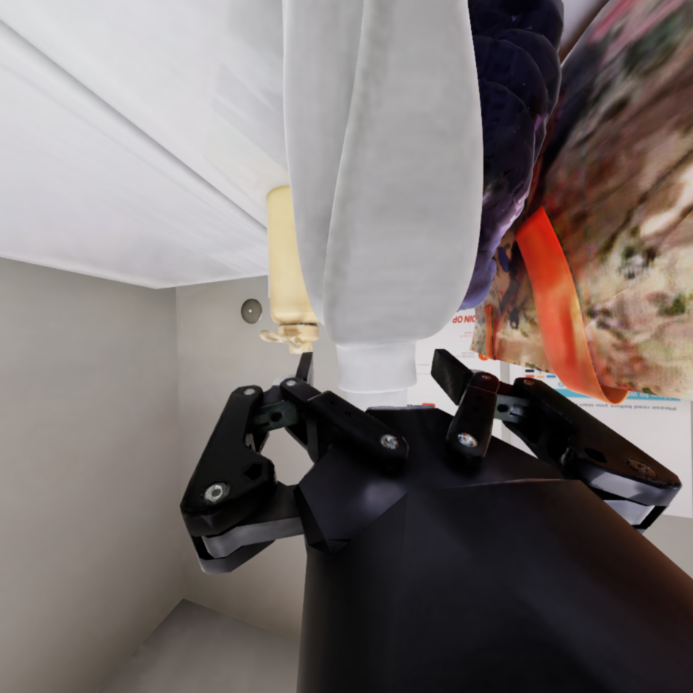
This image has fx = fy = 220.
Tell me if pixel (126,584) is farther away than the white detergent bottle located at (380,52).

Yes

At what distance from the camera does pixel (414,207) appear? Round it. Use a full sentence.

From the lens, pixel (414,207) is about 7 centimetres away.

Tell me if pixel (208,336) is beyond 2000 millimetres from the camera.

No

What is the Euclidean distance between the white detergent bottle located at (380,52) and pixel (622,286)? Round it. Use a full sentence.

The vector from the white detergent bottle located at (380,52) to pixel (622,286) has a length of 22 centimetres.

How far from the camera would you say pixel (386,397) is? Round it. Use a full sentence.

Relative to the camera, pixel (386,397) sits at a depth of 14 centimetres.

